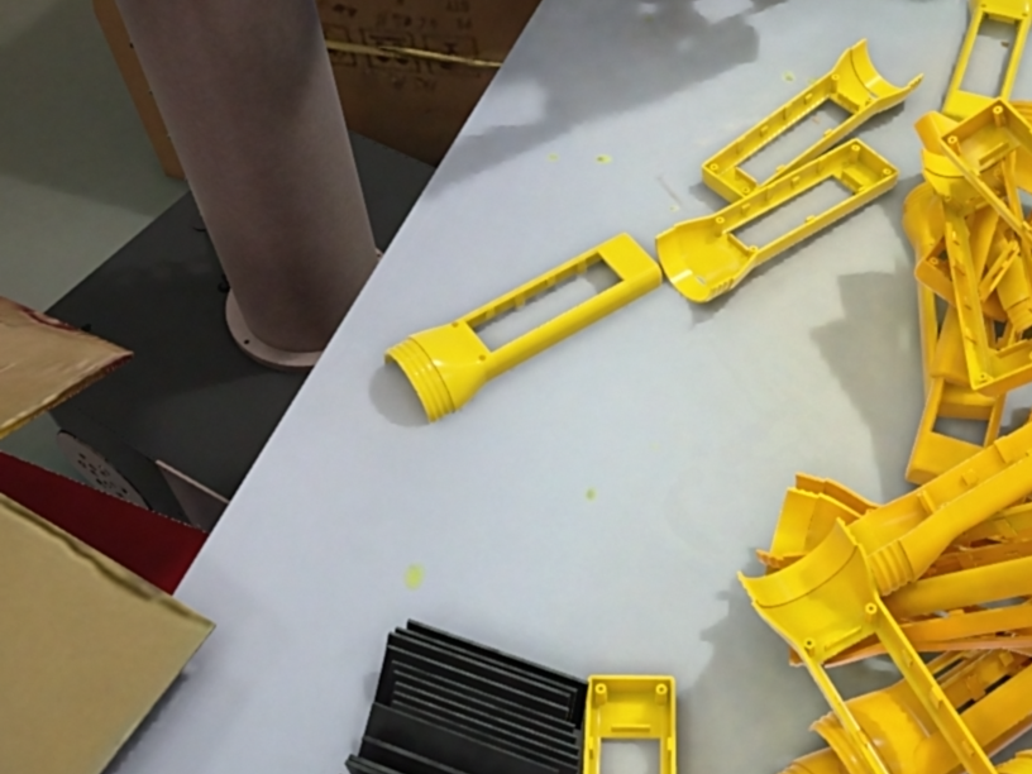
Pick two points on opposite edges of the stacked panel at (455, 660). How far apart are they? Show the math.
True span ≈ 9.0 cm
Opposite edges: (387, 637), (568, 700)
Span in the image = √((568 − 387)² + (700 − 637)²) = 192 px
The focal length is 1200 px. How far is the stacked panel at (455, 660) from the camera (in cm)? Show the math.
Depth = focal length × true span / span in the image = 1200 × 9.0 / 192 = 56.2 cm
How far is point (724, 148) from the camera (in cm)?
78.5
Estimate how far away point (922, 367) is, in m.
0.680
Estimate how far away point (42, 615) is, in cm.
53.0
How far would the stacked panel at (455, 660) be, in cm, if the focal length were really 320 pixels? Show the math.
Depth = focal length × true span / span in the image = 320 × 9.0 / 192 = 15.0 cm
